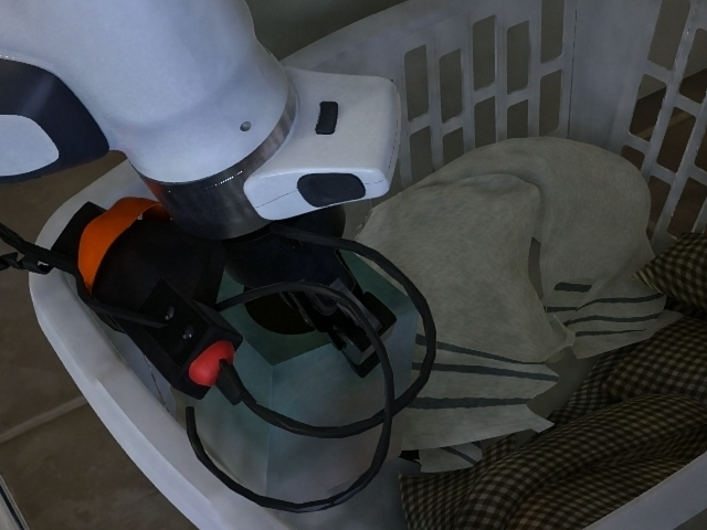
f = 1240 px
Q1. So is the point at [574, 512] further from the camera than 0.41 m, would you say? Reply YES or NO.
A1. YES.

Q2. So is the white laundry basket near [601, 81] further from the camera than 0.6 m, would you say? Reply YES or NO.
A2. YES.

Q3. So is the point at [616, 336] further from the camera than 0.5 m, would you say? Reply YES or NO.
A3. YES.

